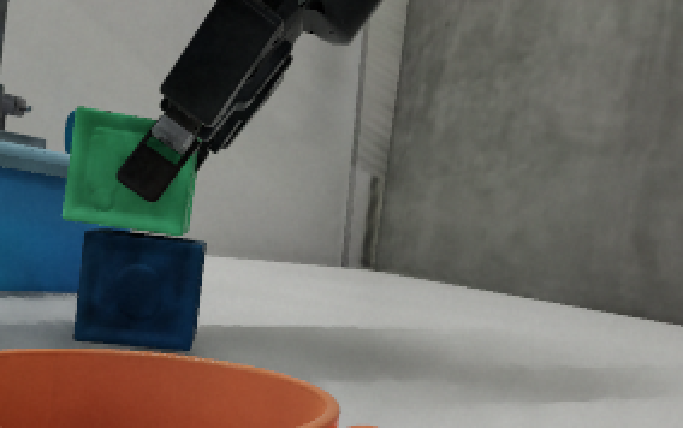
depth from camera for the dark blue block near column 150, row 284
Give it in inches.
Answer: 15.9 inches
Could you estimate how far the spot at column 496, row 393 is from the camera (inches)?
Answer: 15.0 inches
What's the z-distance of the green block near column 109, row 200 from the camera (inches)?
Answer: 15.6 inches
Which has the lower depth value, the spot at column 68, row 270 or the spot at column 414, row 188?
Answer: the spot at column 68, row 270
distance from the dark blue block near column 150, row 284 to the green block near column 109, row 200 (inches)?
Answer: 1.7 inches
